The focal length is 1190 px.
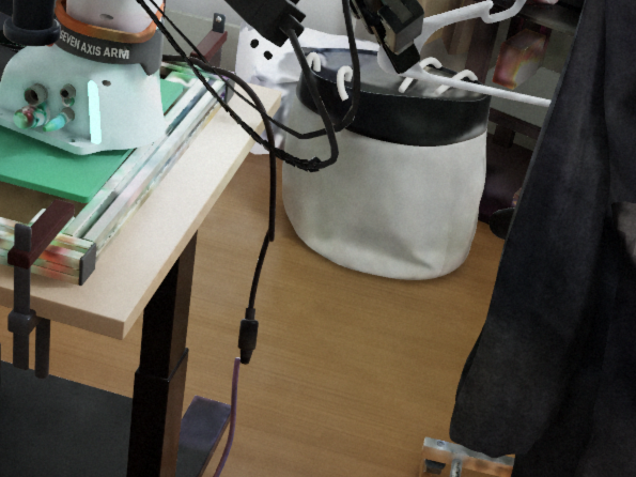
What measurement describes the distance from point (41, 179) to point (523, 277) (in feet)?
2.15

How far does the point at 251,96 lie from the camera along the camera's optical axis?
1.62 metres

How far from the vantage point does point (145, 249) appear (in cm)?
134.4

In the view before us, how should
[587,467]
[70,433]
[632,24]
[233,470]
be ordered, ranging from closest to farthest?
[632,24] → [587,467] → [70,433] → [233,470]

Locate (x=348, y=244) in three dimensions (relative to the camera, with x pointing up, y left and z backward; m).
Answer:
(-0.013, -0.069, -2.662)

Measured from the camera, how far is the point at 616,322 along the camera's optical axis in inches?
36.58

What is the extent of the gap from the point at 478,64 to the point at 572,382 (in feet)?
6.38

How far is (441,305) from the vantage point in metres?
2.63

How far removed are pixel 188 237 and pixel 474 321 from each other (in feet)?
4.27

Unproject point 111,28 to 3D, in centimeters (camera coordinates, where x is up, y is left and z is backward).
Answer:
(23.8, 23.4, -135.2)

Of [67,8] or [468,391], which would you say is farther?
[67,8]

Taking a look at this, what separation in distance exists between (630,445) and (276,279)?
66.10 inches

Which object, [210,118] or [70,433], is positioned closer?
[210,118]

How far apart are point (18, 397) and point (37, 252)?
2.741 feet

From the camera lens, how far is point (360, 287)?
2644 mm

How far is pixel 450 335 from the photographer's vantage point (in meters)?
2.54

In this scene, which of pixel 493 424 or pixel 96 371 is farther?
pixel 96 371

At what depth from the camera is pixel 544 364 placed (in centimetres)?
92.6

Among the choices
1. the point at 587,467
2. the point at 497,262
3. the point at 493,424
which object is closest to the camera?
the point at 493,424

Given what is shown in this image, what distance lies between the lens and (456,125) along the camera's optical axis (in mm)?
2601

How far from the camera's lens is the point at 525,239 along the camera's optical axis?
35.09 inches

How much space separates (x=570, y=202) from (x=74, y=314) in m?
0.58

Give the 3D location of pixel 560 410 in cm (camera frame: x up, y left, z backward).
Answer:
(-14.4, -20.4, -100.2)
